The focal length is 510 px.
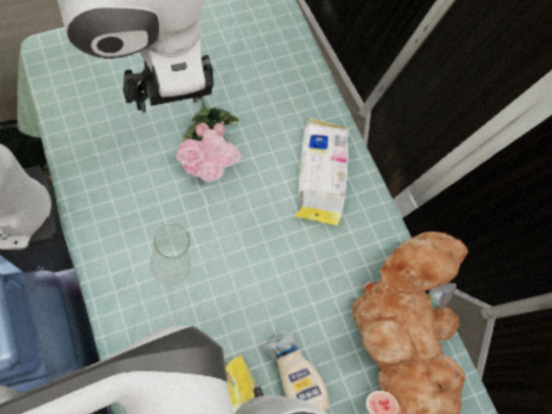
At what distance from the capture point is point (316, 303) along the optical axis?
111.7 centimetres

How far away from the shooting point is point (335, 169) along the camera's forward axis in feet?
3.912

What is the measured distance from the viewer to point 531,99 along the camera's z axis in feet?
3.418

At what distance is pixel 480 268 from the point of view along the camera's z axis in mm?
1715

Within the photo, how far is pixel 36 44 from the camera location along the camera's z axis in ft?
3.890

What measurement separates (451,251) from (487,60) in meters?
0.473

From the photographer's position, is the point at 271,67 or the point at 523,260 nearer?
the point at 271,67

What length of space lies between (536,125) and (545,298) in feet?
2.652

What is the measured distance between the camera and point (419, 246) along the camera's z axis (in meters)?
1.069

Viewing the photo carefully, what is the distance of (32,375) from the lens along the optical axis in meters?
1.072

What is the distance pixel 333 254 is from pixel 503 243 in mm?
610

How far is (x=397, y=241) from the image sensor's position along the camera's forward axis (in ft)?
3.936

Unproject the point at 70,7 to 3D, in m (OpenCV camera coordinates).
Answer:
(-0.238, -0.231, 0.564)

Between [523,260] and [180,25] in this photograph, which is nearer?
[180,25]

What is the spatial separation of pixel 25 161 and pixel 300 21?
94.9 cm

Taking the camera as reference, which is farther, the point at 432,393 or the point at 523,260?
the point at 523,260

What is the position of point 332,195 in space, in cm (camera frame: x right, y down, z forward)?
(12.1, -2.7, 117.0)
